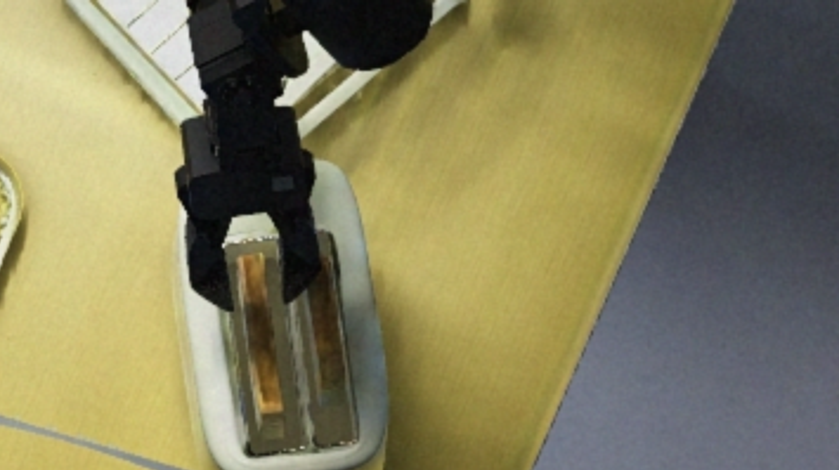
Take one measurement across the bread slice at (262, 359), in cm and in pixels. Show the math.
Physical size ≈ 13.3 cm
Opposite edges: (248, 255), (273, 439)
Apparent size = √((273 - 248)² + (439 - 255)²) = 186 px
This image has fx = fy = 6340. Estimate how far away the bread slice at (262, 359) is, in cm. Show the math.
Depth = focal length · physical size / apparent size = 6340 · 13.3 / 186 = 453.3 cm
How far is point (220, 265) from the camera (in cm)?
435.9
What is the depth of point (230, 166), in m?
4.236
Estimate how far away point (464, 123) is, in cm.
463.3
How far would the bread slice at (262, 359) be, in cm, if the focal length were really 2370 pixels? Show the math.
Depth = focal length · physical size / apparent size = 2370 · 13.3 / 186 = 169.5 cm
